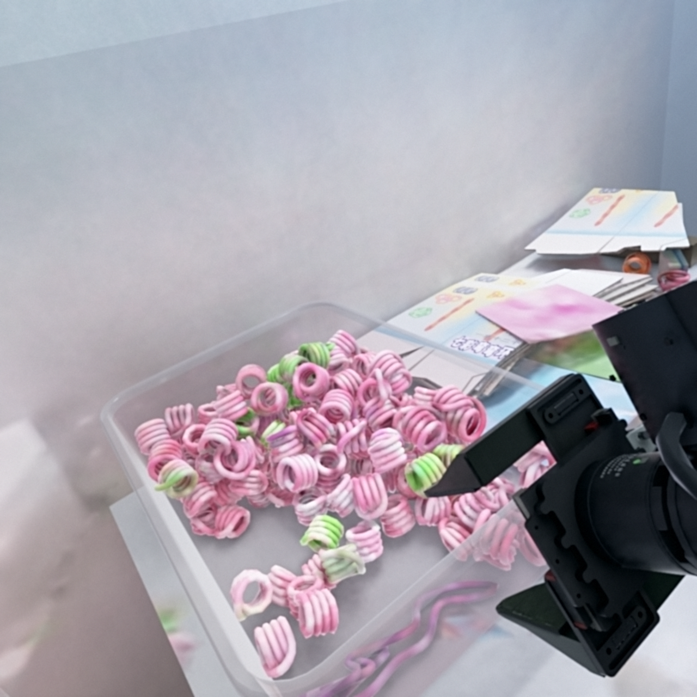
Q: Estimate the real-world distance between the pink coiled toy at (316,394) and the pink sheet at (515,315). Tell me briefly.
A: About 0.349 metres apart.
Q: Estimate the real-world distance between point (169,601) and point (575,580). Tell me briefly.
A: About 0.423 metres apart.
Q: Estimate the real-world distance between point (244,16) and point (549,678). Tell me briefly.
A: About 0.750 metres apart.
